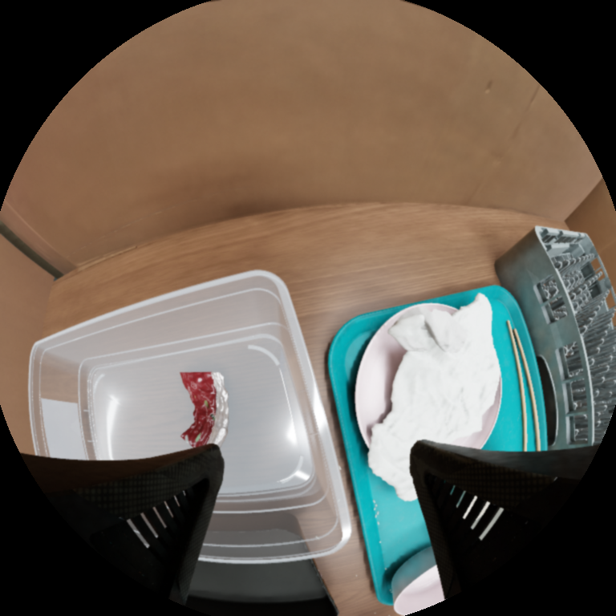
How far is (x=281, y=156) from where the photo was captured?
8.37 inches

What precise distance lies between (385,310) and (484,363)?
0.432 ft

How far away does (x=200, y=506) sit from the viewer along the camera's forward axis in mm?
44

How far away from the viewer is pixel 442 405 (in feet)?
0.562

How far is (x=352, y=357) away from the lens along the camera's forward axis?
0.712 feet

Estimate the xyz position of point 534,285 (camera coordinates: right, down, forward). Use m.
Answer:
(0.324, -0.032, 0.198)

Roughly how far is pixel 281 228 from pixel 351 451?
27.3cm

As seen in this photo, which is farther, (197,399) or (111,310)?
(111,310)

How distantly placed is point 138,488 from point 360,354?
21.3 cm

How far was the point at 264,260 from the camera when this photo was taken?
265 mm

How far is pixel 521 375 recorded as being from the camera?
0.196 meters

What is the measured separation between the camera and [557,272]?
15.5cm

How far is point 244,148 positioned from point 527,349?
0.457 meters

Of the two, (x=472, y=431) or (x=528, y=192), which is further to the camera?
(x=528, y=192)

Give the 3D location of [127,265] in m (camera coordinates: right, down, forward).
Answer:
(-0.284, -0.067, 0.264)

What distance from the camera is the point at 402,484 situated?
0.136 metres

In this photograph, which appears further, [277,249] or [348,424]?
[277,249]

